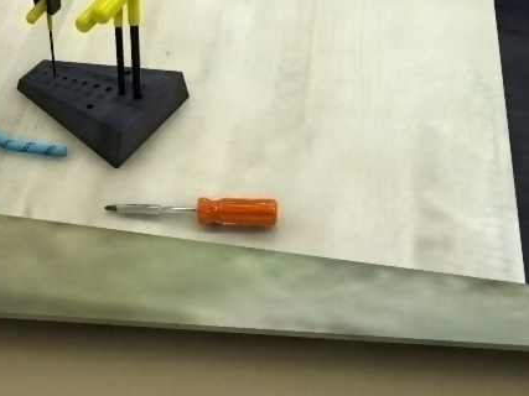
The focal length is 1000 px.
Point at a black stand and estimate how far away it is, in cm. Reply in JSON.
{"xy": [113, 129], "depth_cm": 114.5}
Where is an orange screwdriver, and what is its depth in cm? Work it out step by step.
Pixel: (239, 212)
Edges: (105, 209), (278, 212)
Apparent size = sqrt((278 - 105)^2 + (212 - 209)^2) = 173 px
True size: about 19.1 cm
Distance = focal length * true size / apparent size = 1000 * 19.1 / 173 = 110.4 cm
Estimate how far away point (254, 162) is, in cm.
116.5
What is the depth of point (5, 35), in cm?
136.0
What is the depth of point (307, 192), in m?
1.128
